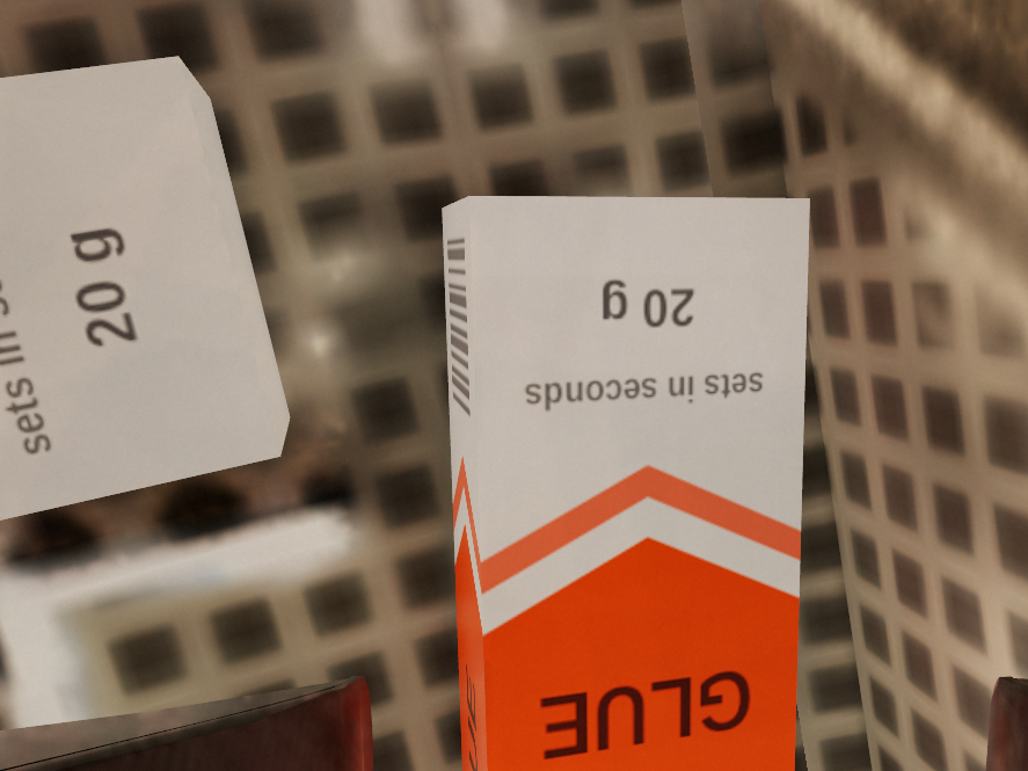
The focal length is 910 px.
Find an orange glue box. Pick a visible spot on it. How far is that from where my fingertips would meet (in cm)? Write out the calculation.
Where the fingertips would meet: pixel (674, 756), depth ≈ 7.7 cm
Orange glue box: pixel (582, 334), depth ≈ 9.6 cm
Forward = object depth - fingertip depth = 9.6 - 7.7 = 1.9 cm
Right of the fingertips ≈ -0.8 cm
Down from the fingertips ≈ -3.7 cm
Total distance = √(forward² + right² + down²) = √(1.9² + (-0.8)² + (-3.7)²) = 4.2 cm
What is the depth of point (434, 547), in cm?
11.9
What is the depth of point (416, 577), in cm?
11.9
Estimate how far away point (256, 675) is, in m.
0.115
